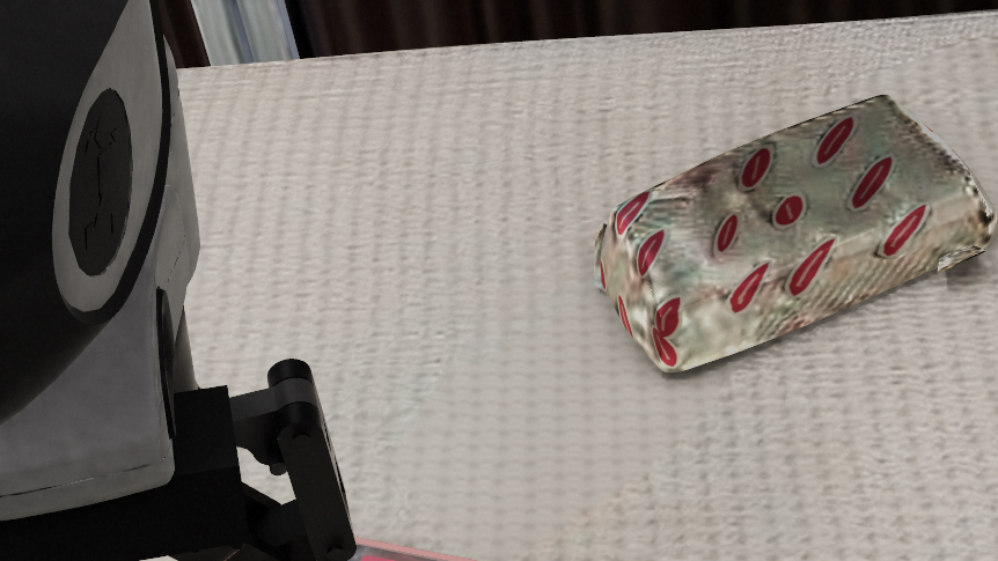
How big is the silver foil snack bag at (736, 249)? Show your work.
True size ≈ 15.8 cm
Opposite edges: (610, 300), (962, 160)
Size in pixels = sqrt((962 - 610)^2 + (300 - 160)^2) = 379 px
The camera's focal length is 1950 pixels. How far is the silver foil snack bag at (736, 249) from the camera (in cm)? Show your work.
Depth = focal length * true size / size in pixels = 1950 * 15.8 / 379 = 81.3 cm
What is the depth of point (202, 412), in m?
0.430
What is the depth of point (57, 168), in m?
0.311
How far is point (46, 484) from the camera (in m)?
0.394
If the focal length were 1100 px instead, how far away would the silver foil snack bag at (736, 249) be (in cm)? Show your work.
Depth = focal length * true size / size in pixels = 1100 * 15.8 / 379 = 45.9 cm
